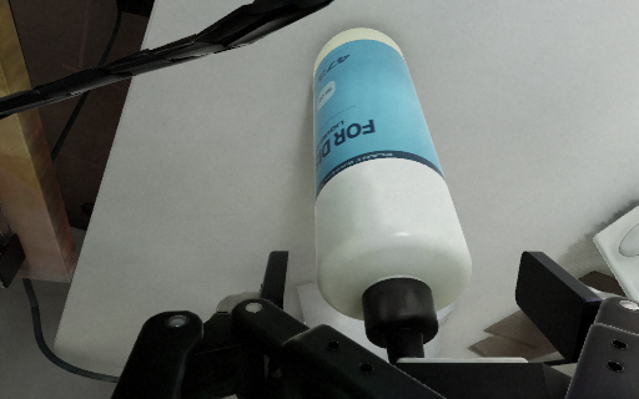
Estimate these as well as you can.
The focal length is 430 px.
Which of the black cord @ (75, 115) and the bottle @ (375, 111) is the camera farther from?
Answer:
black cord
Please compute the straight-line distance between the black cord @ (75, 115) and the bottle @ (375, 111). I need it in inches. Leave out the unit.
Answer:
26.1
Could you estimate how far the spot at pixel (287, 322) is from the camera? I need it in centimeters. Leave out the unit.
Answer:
10.5
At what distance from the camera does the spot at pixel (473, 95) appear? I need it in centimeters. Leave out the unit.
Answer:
31.0
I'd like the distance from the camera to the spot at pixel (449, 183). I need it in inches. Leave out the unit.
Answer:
14.6
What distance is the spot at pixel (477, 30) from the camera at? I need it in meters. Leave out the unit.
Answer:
0.276
